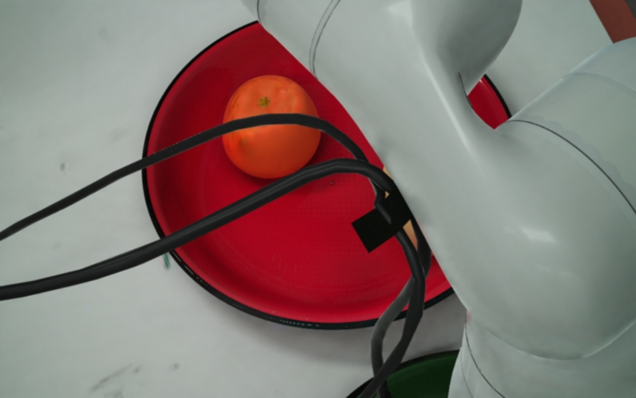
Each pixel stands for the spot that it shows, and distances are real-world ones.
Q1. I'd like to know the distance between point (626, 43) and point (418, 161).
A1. 73 mm

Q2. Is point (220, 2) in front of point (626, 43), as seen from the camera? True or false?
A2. false

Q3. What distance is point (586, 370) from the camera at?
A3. 495 mm

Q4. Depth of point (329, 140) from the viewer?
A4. 1015 mm

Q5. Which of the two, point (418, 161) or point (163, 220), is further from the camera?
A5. point (163, 220)

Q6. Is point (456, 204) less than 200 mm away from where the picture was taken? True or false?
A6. false

